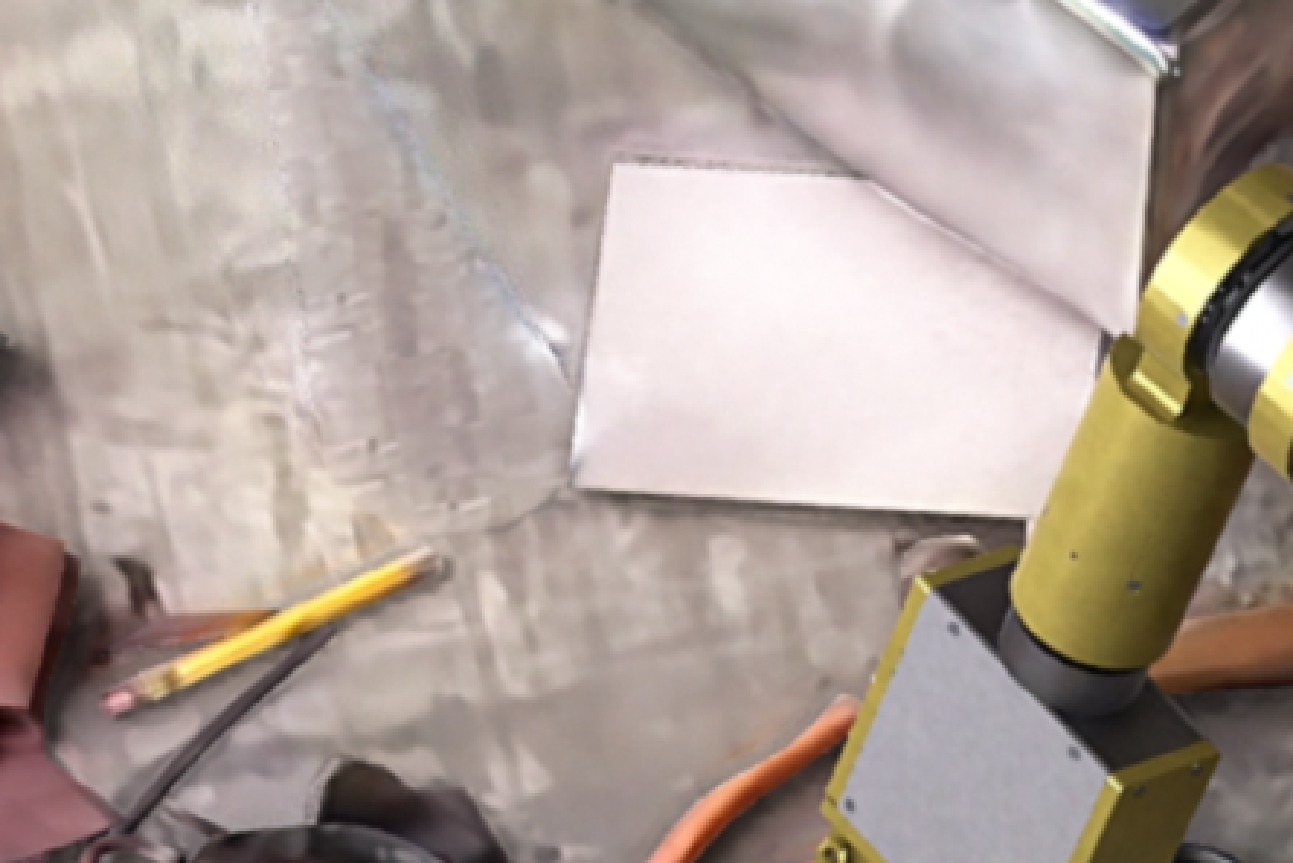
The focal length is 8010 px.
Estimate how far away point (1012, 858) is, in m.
2.259
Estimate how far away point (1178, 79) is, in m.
2.637
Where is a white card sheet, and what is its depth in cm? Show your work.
Pixel: (835, 364)
Opposite edges: (590, 325), (1094, 360)
Span in pixels = √((1094 − 590)² + (360 − 325)²) = 505 px
Real span ≈ 17.3 cm
Depth = focal length × real span ÷ span in pixels = 8010 × 17.3 ÷ 505 = 274.4 cm
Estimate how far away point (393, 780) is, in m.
2.631
